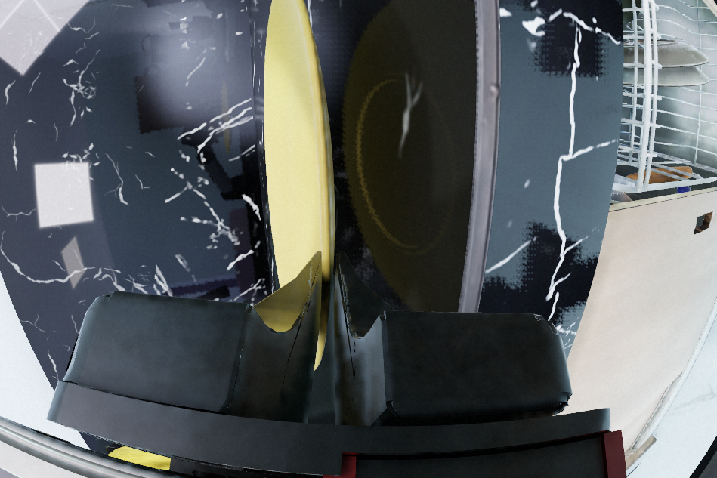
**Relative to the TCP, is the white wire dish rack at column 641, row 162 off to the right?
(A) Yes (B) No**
(A) Yes

